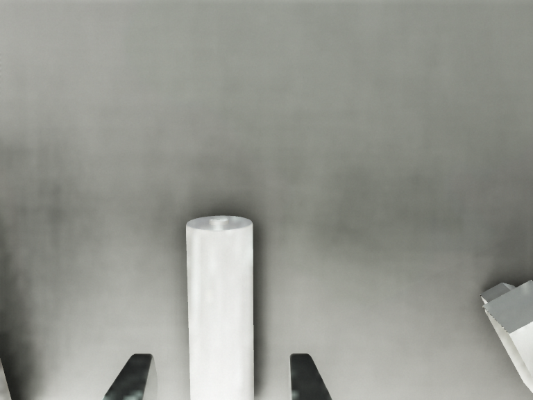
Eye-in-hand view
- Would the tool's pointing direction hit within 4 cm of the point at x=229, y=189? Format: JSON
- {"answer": true}
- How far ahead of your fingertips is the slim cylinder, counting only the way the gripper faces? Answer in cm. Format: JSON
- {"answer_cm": 1.3}
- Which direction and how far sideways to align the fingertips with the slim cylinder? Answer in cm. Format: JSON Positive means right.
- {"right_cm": -0.4}
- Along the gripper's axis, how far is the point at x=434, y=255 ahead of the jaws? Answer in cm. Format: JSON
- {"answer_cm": 2.8}
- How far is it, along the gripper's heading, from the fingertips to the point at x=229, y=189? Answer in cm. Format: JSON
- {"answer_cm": 3.6}
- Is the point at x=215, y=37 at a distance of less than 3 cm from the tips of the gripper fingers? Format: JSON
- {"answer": false}
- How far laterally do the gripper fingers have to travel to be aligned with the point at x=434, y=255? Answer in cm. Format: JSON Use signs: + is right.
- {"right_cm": 4.8}
